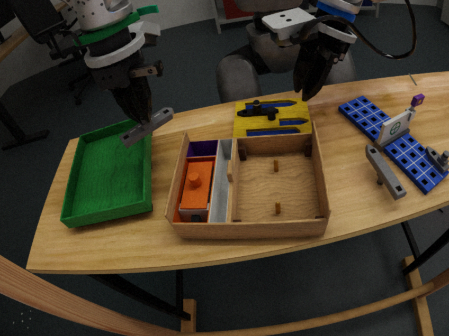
**Planning a pinch grasp on the box located at <284, 183>: how wide is it in centimetres? No need to be exact.**
I'd put it at 18cm.

